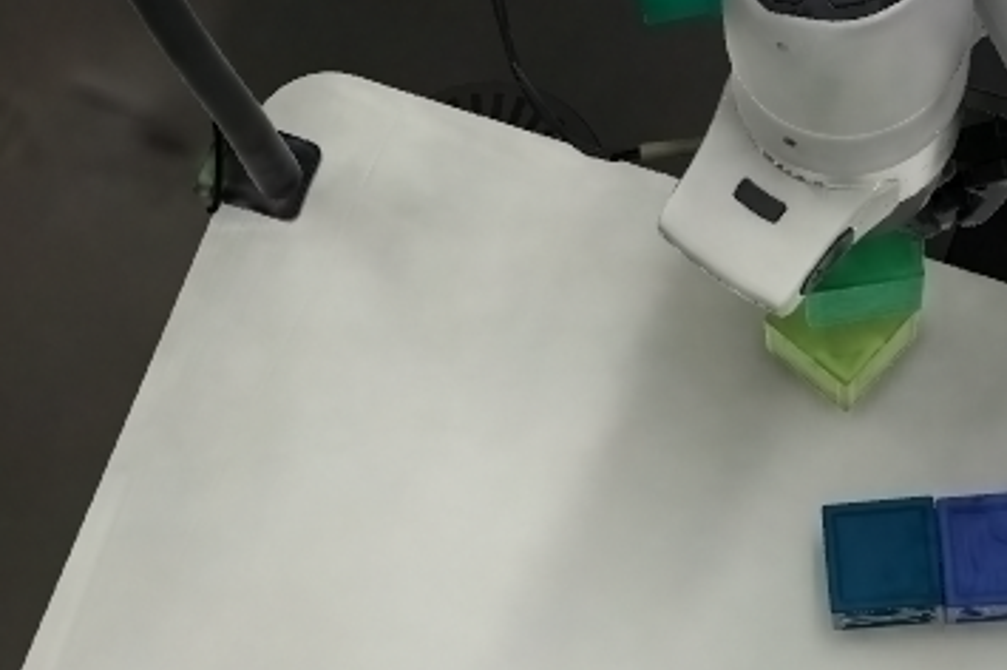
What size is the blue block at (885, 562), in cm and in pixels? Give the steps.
Physical span ≈ 5.4 cm
Edges: (825, 568), (938, 558)
Span in the image = √((938 - 825)² + (568 - 558)²) = 113 px
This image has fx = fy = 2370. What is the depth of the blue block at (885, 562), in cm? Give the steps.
Distance = focal length · physical span / span in the image = 2370 · 5.4 / 113 = 113.3 cm
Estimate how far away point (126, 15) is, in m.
2.05
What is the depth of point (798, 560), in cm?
121.6
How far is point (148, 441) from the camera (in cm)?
130.6
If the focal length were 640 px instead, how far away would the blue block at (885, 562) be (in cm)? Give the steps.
Distance = focal length · physical span / span in the image = 640 · 5.4 / 113 = 30.6 cm
